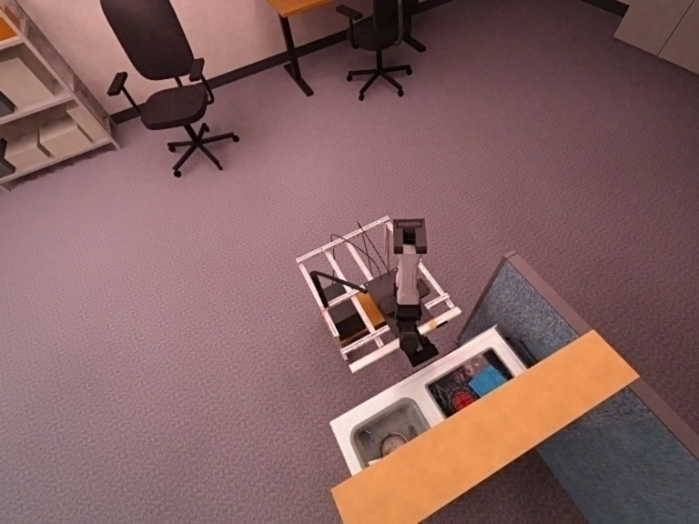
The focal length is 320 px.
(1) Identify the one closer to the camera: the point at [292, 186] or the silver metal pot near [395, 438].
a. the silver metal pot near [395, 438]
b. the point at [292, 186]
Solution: a
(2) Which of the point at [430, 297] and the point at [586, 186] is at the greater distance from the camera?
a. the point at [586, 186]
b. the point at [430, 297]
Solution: a
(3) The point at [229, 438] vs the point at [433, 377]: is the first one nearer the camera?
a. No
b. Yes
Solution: a
